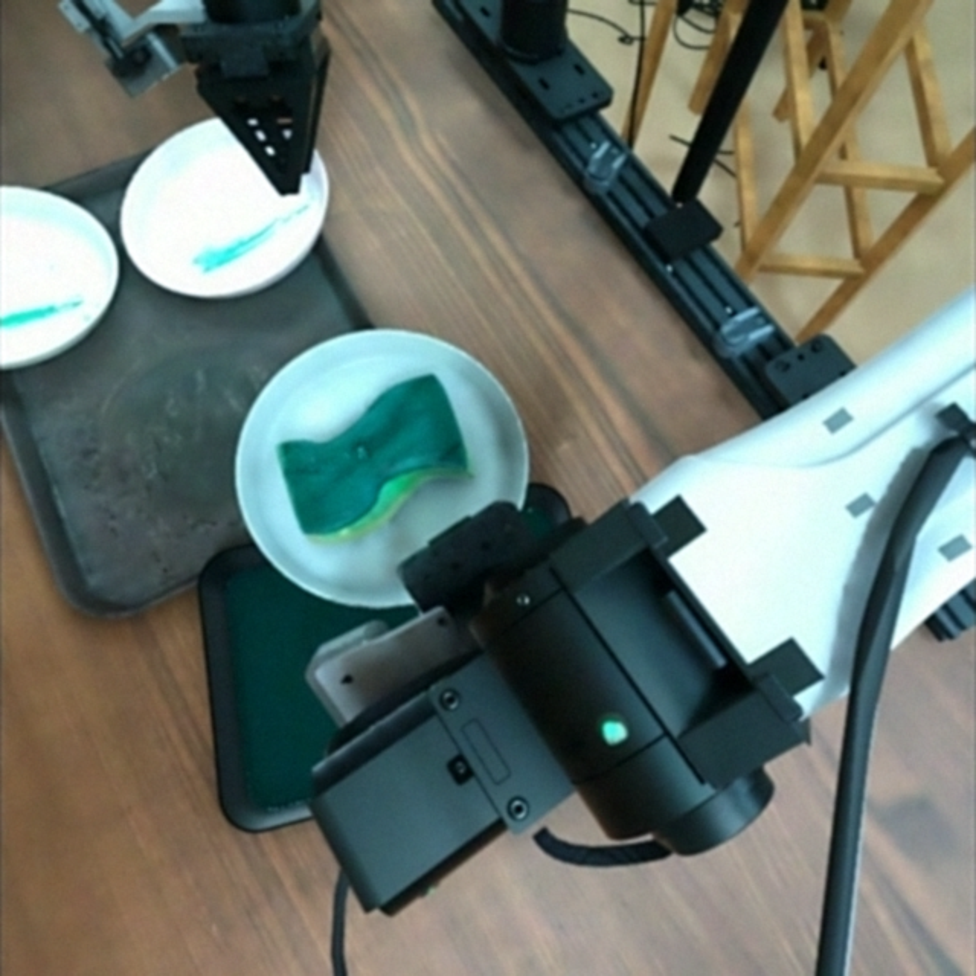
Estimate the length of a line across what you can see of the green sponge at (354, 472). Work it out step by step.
True size ≈ 11.2 cm
Endpoints: (291, 504), (457, 422)
Size in the image = √((457 − 291)² + (504 − 422)²) = 185 px
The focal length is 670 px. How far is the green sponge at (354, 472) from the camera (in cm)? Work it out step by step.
Depth = focal length × true size / size in the image = 670 × 11.2 / 185 = 40.6 cm
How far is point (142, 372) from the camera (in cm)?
56.5
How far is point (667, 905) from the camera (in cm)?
44.9
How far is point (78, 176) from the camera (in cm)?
61.1
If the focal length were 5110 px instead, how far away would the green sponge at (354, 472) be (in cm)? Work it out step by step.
Depth = focal length × true size / size in the image = 5110 × 11.2 / 185 = 309.4 cm
